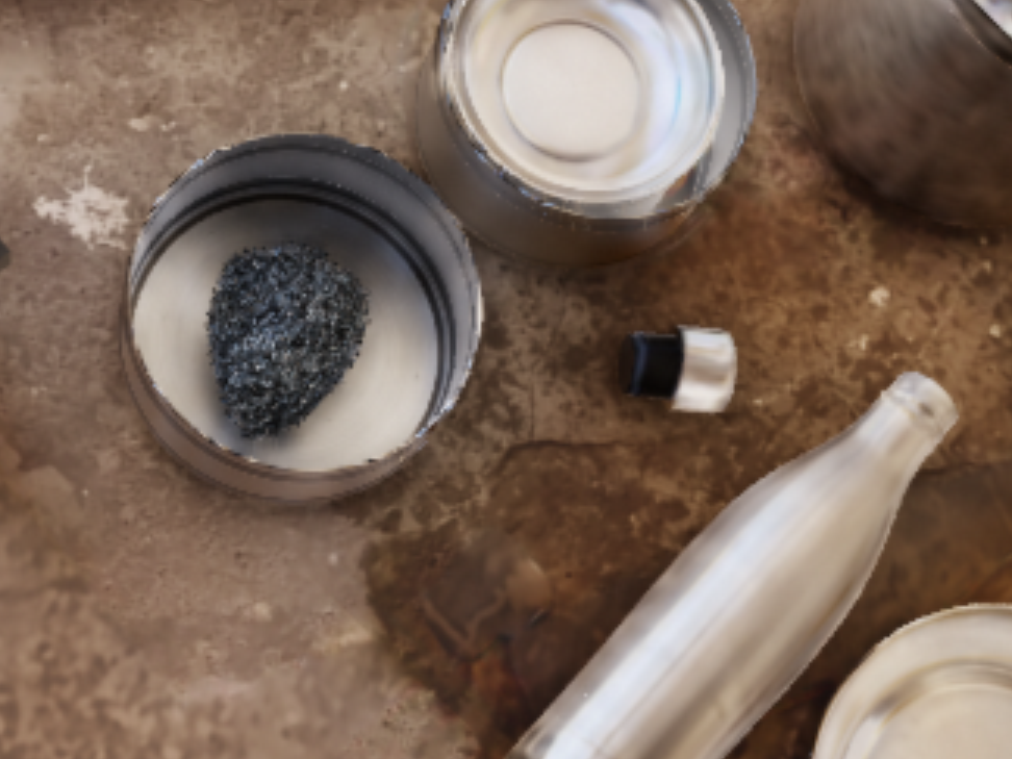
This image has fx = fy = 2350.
width of the bottle cap in scene	2.0 inches
camera range to the bottle cap	39.7 inches
camera range to the steel water bottle at (682, 719)	36.5 inches
